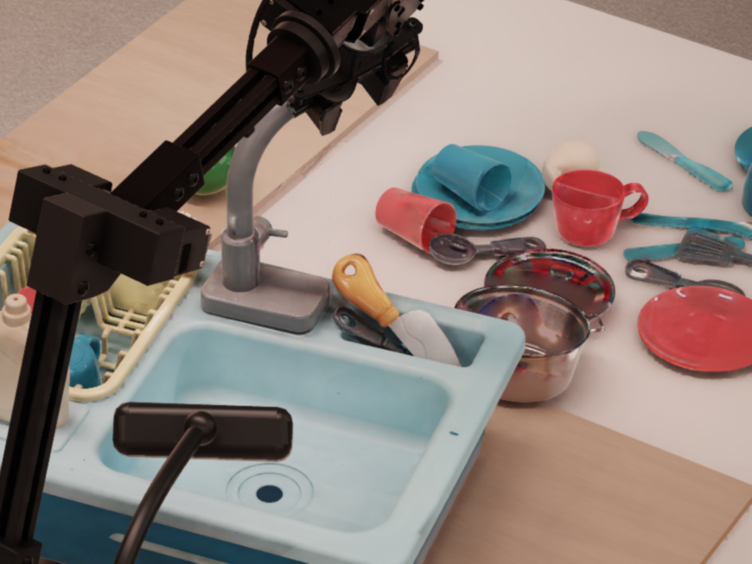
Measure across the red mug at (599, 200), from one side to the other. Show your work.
Real span ≈ 6.1 cm
Opposite edges: (599, 171), (599, 244)
Span in the image = 244 − 171 = 73 px
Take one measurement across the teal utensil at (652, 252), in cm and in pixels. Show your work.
Real span ≈ 4.4 cm
Opposite edges: (623, 256), (677, 250)
Span in the image = √((677 − 623)² + (256 − 250)²) = 54 px
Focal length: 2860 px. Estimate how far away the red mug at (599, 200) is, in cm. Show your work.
Depth = focal length × real span / span in the image = 2860 × 6.1 / 73 = 239.0 cm
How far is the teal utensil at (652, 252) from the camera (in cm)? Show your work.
Depth = focal length × real span / span in the image = 2860 × 4.4 / 54 = 233.0 cm
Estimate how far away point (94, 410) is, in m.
1.902
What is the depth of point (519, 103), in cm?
243.0
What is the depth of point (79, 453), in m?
1.866
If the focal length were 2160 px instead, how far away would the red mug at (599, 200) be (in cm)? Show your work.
Depth = focal length × real span / span in the image = 2160 × 6.1 / 73 = 180.5 cm
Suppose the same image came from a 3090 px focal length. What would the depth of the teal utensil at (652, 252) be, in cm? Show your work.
Depth = focal length × real span / span in the image = 3090 × 4.4 / 54 = 251.8 cm
